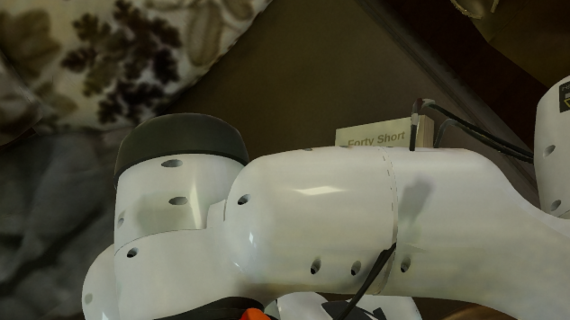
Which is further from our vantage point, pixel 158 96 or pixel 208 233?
pixel 158 96

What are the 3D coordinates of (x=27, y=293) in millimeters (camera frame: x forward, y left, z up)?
(2773, 323, -168)

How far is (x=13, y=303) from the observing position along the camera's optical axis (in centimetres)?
276.4

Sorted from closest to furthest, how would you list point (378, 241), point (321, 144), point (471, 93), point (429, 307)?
point (378, 241) → point (429, 307) → point (321, 144) → point (471, 93)

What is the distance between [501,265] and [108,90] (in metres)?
1.337

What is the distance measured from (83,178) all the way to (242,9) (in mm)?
301

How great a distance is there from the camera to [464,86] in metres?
2.995

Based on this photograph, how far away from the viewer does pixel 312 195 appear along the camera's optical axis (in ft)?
5.138

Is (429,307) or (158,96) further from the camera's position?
(158,96)

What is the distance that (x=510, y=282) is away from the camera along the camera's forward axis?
1.604m

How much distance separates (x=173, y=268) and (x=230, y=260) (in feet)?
0.142

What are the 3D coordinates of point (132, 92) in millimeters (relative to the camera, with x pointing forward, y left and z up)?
(2870, 198, 88)

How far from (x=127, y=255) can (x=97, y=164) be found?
123.9 cm

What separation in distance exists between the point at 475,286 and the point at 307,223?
5.48 inches

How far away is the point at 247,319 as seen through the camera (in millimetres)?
1587

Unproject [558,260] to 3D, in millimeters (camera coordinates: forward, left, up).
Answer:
(1595, -197, -72)

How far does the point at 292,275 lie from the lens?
158.2cm

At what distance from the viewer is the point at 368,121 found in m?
2.720

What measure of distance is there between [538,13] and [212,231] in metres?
1.317

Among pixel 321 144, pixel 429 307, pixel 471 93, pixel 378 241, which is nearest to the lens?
pixel 378 241

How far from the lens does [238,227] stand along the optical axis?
1581 mm

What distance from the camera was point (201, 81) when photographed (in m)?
2.899

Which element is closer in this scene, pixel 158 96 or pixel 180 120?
pixel 180 120
